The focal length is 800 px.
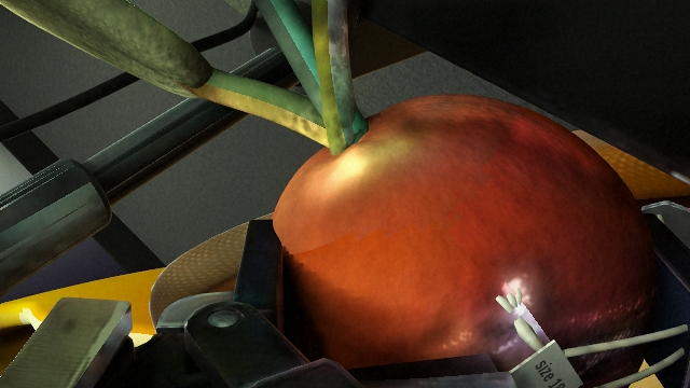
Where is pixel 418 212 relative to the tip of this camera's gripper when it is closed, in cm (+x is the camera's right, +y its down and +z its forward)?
(-1.0, -0.8, -4.0)

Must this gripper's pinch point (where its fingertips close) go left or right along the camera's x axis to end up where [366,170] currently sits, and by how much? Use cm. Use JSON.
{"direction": "left", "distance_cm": 1.8}

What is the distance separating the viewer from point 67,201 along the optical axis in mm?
216

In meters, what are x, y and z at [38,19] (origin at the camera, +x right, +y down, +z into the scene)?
(-0.075, -0.043, 0.197)

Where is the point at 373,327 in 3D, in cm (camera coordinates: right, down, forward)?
(0.5, 2.2, 13.3)

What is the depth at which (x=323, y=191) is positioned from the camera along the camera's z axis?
14.4 cm

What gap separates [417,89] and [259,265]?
4.302 feet

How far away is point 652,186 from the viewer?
1.636ft

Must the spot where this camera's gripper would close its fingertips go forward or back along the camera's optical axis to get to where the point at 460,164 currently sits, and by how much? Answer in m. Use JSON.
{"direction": "back", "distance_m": 0.038}

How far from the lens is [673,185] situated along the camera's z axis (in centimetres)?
49.6

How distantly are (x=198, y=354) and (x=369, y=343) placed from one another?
0.033 m

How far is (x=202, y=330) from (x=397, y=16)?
0.537 feet

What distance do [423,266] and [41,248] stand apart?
125mm

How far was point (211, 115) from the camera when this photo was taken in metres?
0.247

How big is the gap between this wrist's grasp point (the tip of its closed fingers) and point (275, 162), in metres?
1.592

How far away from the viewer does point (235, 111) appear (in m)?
0.253

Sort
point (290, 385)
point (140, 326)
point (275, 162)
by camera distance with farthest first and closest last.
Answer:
point (275, 162)
point (140, 326)
point (290, 385)

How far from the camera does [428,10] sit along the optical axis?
24.6cm

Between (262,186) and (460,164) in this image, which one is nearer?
(460,164)

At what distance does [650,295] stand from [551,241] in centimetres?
2.6

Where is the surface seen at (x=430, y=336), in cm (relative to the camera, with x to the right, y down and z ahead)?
(1.4, 2.3, 13.0)

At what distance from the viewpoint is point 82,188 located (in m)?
0.219

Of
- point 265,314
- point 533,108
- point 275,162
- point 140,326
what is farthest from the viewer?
point 275,162

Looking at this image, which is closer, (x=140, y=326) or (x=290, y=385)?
(x=290, y=385)

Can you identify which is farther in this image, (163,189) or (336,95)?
(163,189)

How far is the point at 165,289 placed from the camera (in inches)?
25.07

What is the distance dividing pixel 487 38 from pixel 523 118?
0.098m
